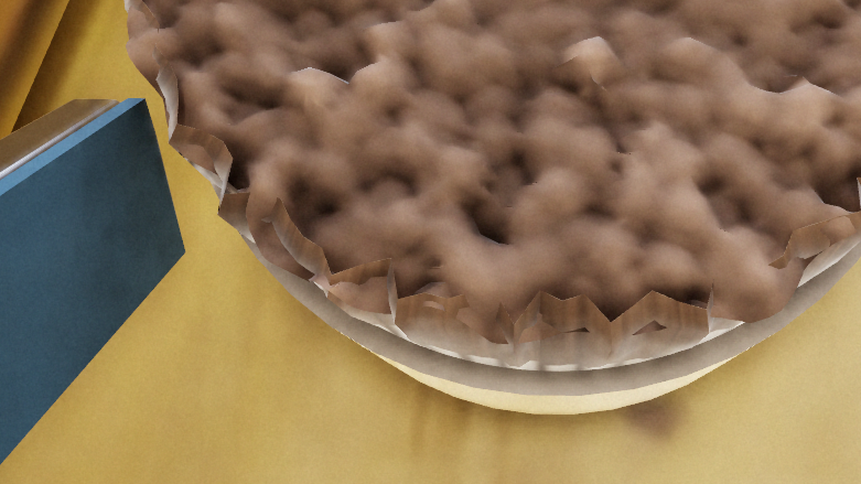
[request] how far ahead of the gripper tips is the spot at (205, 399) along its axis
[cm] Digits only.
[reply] 1.0
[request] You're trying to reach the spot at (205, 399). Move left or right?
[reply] left
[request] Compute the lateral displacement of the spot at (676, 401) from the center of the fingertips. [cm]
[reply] right 2.0
